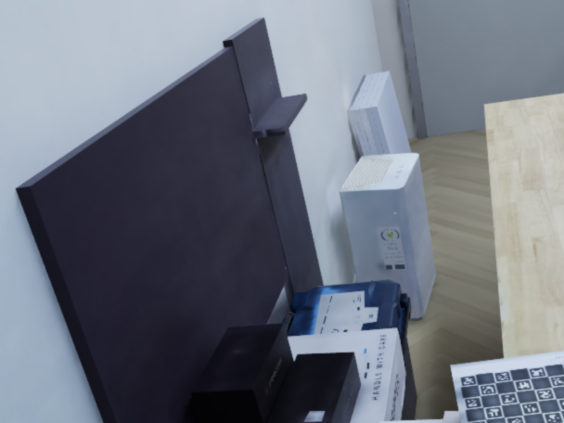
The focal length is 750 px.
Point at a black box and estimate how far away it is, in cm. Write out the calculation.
Pixel: (327, 404)
Opposite edges: (279, 394), (351, 415)
Apparent size = sqrt((351 - 279)**2 + (415 - 394)**2) = 75 px
True size ~ 13.0 cm
Depth = focal length * true size / apparent size = 750 * 13.0 / 75 = 130.0 cm
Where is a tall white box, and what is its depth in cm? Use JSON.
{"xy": [373, 200], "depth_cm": 243.0}
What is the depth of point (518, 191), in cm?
169.8
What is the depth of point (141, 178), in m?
1.18
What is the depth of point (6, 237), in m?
0.88
